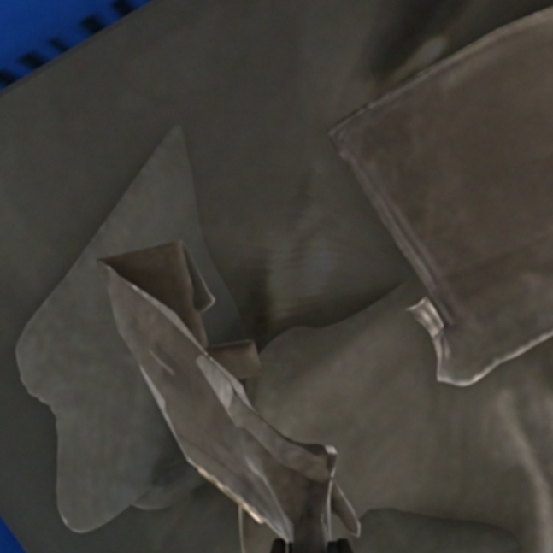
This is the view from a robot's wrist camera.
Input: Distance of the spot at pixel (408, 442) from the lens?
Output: ~33.6 centimeters
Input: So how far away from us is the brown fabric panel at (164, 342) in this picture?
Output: ~24.2 centimeters
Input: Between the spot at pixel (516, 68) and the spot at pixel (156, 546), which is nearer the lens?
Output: The spot at pixel (516, 68)
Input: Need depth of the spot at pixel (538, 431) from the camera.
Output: ~32.5 centimeters
